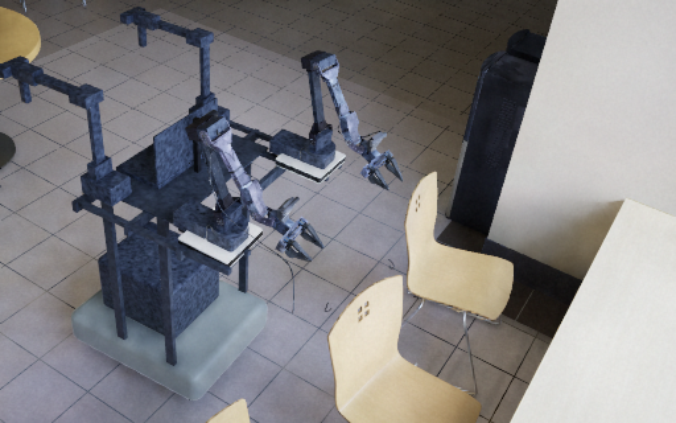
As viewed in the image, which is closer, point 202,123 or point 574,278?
point 202,123

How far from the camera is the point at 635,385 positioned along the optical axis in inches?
95.56

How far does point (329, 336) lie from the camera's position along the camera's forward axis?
2.38 meters

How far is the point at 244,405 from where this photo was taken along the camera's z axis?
216.1 centimetres

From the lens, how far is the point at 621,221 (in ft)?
10.32

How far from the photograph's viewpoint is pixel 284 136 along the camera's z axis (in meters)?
2.80

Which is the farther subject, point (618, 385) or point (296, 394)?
point (296, 394)

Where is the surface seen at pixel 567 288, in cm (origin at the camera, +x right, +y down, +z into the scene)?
(118.8, 40.1, 371.4)

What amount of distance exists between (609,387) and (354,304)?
90.0 cm

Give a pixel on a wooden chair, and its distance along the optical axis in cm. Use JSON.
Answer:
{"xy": [491, 292], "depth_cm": 313.1}

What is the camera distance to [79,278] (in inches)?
140.87

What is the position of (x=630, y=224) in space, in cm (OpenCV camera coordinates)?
(128.2, 5.5, 313.8)

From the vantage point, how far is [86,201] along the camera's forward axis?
8.154 ft

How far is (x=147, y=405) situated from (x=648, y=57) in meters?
2.54

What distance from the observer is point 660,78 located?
2.95m

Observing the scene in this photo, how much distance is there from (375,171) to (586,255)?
1.55m

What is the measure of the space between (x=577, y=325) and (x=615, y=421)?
0.41 m

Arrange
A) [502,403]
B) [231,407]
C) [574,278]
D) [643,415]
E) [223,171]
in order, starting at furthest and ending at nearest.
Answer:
1. [574,278]
2. [502,403]
3. [223,171]
4. [643,415]
5. [231,407]
